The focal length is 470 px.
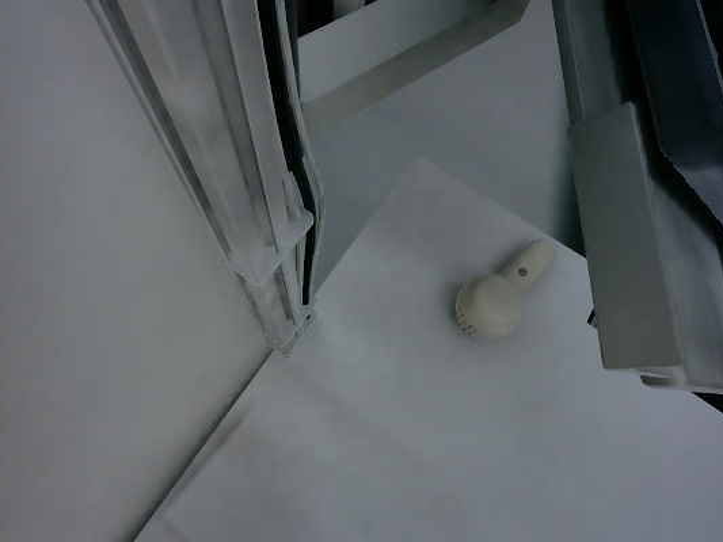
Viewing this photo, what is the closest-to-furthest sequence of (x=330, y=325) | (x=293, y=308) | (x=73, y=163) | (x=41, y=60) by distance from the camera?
(x=41, y=60)
(x=73, y=163)
(x=293, y=308)
(x=330, y=325)

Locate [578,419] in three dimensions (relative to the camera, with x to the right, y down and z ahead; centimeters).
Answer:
(20.3, 13.9, 43.8)

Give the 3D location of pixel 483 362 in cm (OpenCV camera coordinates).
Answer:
(11.8, 8.8, 45.1)

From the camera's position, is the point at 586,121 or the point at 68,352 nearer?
the point at 586,121

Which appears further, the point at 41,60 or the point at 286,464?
the point at 286,464

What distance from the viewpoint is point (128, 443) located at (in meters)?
0.276

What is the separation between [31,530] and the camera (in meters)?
0.230

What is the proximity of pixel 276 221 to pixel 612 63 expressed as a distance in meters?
0.144

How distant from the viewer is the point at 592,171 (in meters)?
0.081

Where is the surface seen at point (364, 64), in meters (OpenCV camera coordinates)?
(0.001, -0.097, 0.218)

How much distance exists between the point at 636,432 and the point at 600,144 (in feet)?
1.482

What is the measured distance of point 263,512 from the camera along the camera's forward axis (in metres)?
0.390

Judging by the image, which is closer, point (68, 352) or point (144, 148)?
point (144, 148)

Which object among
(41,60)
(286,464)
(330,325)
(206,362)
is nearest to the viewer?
(41,60)

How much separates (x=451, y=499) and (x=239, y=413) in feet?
0.656

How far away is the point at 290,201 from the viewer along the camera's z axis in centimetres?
22.8

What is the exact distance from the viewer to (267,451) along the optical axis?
407 millimetres

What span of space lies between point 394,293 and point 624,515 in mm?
282

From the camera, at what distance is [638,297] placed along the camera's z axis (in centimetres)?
7.2

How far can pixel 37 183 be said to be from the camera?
4.68 inches

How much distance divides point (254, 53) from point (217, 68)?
1.2 cm

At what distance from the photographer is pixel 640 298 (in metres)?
0.072

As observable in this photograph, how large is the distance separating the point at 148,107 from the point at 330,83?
100mm
